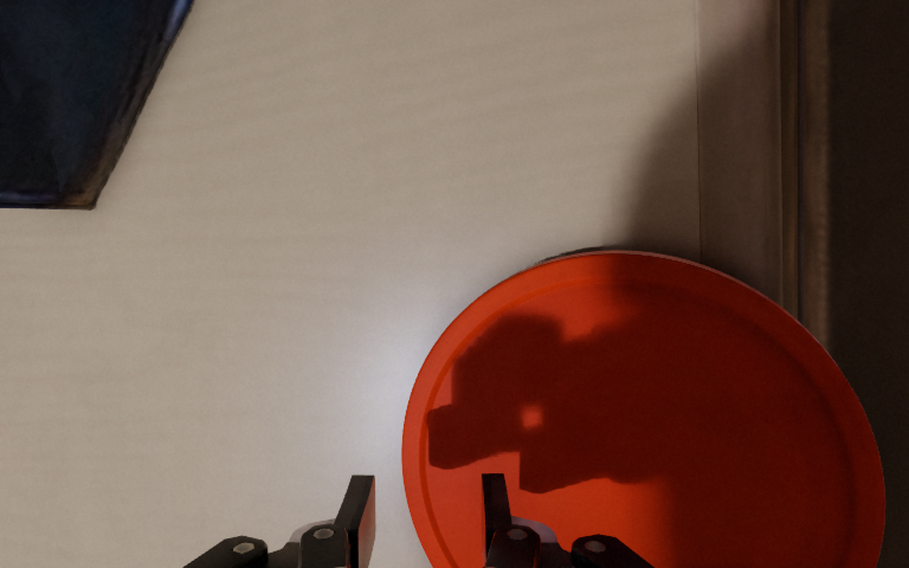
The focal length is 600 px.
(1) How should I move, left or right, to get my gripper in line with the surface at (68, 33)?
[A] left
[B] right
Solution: A
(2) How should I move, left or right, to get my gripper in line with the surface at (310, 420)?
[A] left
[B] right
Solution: A
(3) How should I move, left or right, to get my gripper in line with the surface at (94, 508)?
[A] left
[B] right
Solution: A
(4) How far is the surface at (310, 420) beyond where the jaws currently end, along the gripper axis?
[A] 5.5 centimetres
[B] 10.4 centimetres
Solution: A
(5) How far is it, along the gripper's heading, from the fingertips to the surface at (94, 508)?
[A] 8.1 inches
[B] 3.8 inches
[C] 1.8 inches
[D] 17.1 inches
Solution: B
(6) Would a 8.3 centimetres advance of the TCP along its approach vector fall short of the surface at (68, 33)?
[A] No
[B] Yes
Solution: A
